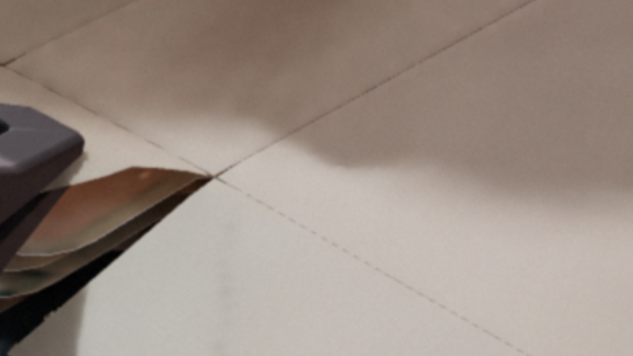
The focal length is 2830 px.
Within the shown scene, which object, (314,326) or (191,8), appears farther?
(191,8)

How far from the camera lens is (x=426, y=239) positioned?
1.595 feet

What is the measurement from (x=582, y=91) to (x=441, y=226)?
2.19 inches

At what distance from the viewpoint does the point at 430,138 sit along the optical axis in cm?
51.3

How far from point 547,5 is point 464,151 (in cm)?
5.8

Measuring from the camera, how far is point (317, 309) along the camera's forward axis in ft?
1.548

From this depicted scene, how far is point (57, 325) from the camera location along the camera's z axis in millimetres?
474

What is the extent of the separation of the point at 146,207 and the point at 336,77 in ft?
0.141

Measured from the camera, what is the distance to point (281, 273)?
47.8 centimetres

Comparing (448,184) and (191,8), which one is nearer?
(448,184)

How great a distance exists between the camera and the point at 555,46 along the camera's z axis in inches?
21.40

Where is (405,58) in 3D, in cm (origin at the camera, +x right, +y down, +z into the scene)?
(1.7, -2.3, 53.5)

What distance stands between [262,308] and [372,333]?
0.064ft

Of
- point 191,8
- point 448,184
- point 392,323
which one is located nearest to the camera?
point 392,323

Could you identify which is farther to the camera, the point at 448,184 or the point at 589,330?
the point at 448,184

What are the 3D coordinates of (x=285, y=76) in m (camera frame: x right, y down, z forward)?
(-0.006, -0.019, 0.526)

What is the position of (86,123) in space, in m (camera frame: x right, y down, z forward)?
(-0.041, -0.010, 0.506)

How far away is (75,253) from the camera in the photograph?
1.704 ft

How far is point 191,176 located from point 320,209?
1.82 inches

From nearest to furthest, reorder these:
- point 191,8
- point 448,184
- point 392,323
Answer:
point 392,323
point 448,184
point 191,8

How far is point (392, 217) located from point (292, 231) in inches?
0.72

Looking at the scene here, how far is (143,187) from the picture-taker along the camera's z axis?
1.728 feet

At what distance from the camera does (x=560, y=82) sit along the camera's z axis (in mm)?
533
